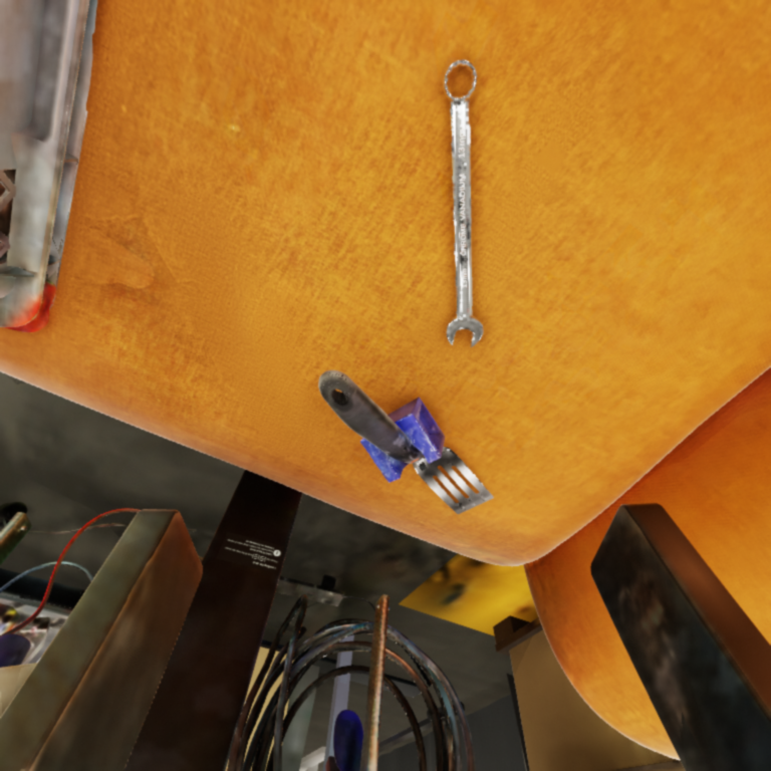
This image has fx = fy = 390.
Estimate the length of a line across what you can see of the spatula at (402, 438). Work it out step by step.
Real span ≈ 6.1 cm
Edges: (374, 461), (432, 416)
Apparent span = sqrt((432 - 374)^2 + (461 - 416)^2) = 73 px
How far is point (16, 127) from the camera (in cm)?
20.6
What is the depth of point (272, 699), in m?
0.280
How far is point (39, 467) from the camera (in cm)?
103.6
